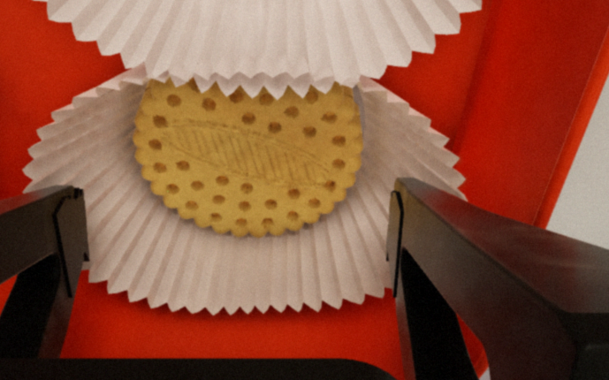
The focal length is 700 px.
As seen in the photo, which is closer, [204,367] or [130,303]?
[204,367]

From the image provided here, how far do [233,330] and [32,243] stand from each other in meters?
0.06

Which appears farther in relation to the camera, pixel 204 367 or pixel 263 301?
pixel 263 301

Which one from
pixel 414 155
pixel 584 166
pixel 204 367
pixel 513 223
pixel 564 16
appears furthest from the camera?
pixel 584 166

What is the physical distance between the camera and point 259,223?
162 mm

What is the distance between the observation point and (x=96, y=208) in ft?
0.49

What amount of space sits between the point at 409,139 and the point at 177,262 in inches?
2.30

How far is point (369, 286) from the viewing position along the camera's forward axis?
14.9 cm

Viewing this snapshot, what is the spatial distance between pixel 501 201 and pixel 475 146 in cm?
2.2

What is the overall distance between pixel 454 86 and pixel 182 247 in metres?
0.07

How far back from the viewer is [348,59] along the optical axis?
0.12 meters

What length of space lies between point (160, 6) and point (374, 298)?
83mm

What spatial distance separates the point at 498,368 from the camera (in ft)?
0.22

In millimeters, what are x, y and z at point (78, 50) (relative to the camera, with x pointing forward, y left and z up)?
(149, 48, 30)

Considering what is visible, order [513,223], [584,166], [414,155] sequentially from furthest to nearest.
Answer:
[584,166]
[414,155]
[513,223]

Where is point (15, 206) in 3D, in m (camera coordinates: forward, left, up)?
(0.103, 0.043, -0.002)

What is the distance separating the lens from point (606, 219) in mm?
181

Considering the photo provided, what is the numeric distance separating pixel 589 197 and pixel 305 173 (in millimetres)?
75

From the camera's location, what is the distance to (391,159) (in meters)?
0.15

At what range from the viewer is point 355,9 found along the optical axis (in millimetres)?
127

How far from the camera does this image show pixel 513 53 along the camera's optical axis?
0.424ft

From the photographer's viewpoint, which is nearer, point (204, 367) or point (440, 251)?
point (204, 367)

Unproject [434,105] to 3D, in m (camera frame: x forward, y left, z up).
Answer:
(0.157, -0.029, 0.019)
